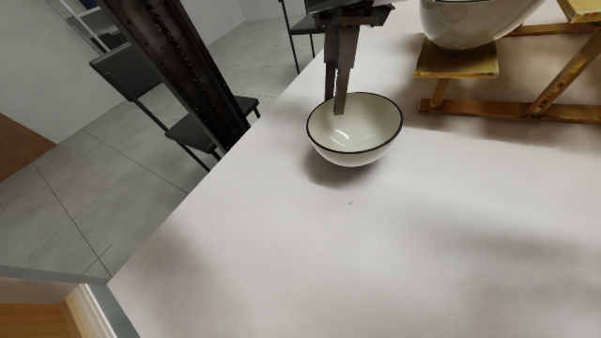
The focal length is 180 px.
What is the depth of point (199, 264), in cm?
22.3
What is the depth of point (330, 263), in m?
0.192
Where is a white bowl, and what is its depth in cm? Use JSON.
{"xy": [353, 132], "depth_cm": 27.6}
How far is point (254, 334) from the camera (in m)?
0.171
